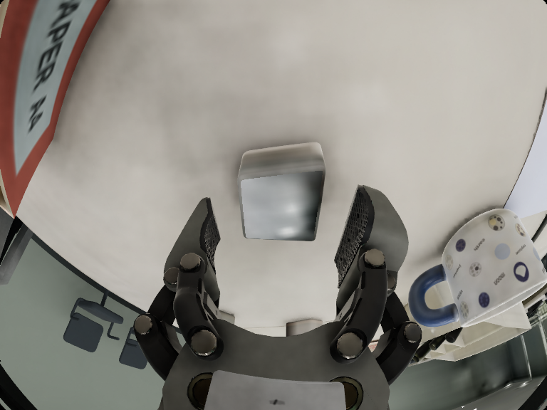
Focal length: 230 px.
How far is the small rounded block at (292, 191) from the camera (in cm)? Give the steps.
Real span: about 4.1 cm
Edge pixels: (238, 191), (323, 191)
Apparent span = 323 - 238 = 85 px
Distance from the camera = focal length * real span / apparent span = 230 * 4.1 / 85 = 11.1 cm
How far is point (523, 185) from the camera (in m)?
0.12
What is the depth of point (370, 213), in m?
0.09
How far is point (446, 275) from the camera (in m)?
0.18
